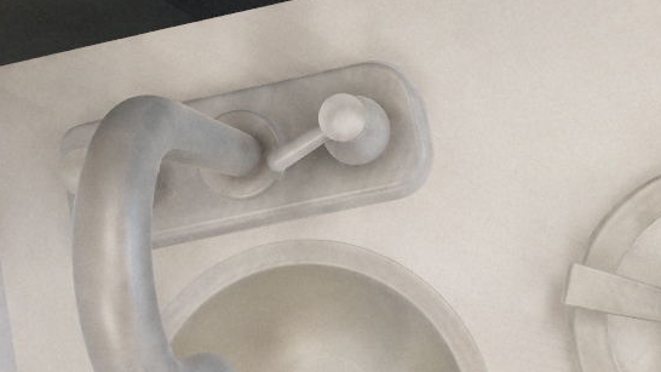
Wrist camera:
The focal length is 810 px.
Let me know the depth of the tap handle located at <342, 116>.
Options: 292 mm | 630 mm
292 mm
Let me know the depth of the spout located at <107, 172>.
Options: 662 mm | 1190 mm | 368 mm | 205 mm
205 mm
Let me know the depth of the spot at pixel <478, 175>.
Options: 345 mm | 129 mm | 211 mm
345 mm
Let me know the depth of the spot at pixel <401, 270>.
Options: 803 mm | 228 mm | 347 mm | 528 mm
347 mm
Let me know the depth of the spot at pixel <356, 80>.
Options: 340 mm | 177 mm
340 mm
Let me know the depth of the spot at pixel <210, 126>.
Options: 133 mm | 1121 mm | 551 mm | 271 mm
271 mm
